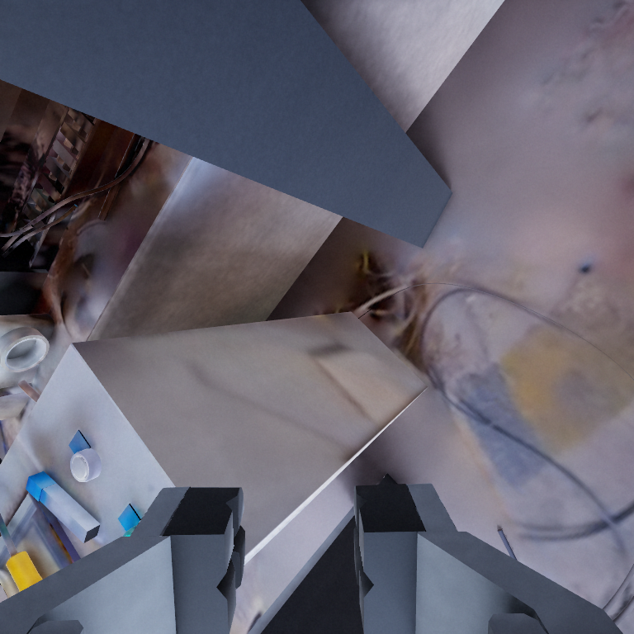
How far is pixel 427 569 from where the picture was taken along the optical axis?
2.54 inches

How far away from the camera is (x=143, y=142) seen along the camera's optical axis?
2.000 ft

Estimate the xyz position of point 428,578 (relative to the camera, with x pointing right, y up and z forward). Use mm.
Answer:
(17, -39, 64)

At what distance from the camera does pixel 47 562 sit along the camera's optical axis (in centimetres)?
44.4

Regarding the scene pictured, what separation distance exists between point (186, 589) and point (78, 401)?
413 mm

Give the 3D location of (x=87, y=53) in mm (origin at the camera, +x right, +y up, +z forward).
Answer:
(-124, 143, 236)

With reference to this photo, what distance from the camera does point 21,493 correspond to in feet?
1.546

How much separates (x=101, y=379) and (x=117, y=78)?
0.877 ft

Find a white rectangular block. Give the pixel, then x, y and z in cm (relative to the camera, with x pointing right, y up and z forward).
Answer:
[84, 532], at (-21.5, -20.0, 40.3)

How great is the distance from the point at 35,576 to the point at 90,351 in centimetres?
23.5

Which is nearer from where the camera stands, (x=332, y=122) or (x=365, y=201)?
(x=332, y=122)

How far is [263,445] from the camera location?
0.485m

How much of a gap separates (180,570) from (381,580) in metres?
0.031

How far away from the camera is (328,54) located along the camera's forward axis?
39.7 centimetres

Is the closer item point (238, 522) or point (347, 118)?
point (238, 522)

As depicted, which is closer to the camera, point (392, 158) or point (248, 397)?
point (248, 397)

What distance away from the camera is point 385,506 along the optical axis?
73 millimetres

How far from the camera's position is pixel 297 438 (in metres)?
0.534
